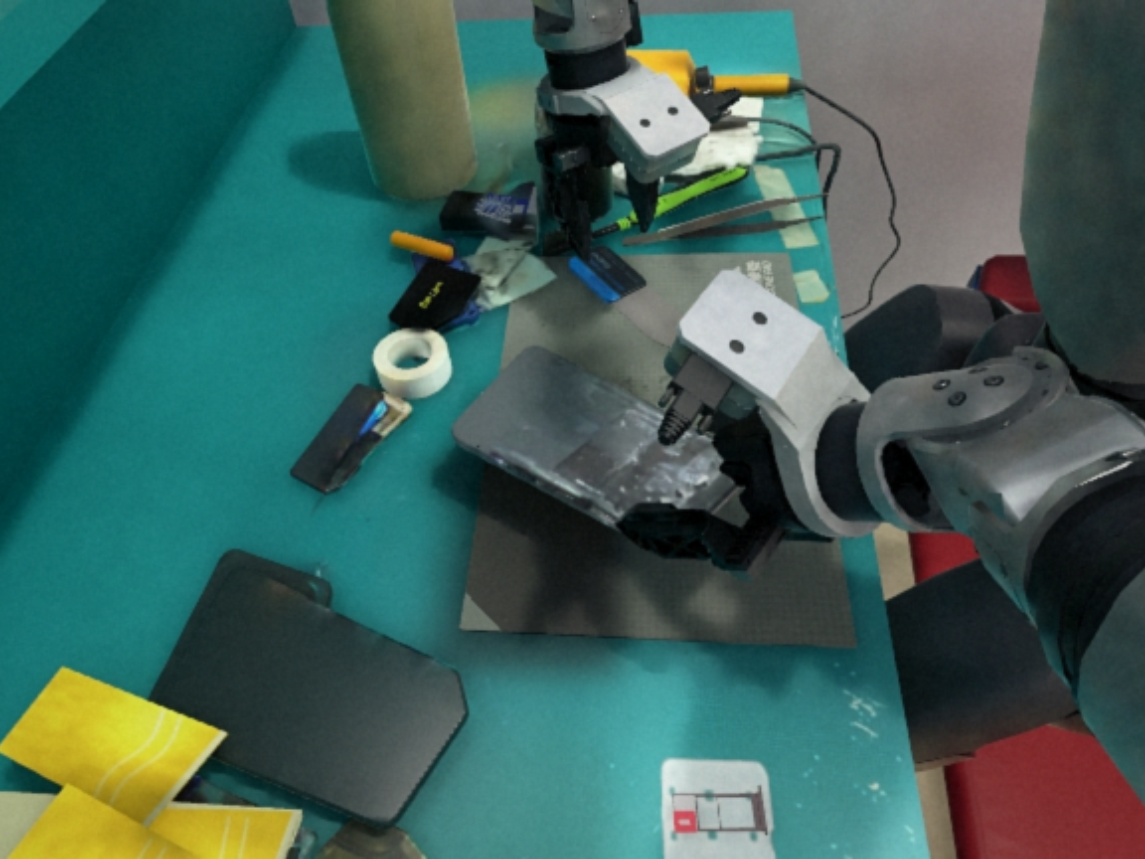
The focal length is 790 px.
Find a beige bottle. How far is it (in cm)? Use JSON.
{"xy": [392, 110], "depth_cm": 61.5}
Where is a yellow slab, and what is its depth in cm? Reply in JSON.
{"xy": [128, 752], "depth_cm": 37.0}
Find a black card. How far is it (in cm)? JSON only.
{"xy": [444, 285], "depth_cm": 59.4}
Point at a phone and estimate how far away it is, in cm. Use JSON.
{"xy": [374, 722], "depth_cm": 39.0}
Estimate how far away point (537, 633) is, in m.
0.428
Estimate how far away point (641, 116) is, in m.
0.452
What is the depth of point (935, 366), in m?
0.561
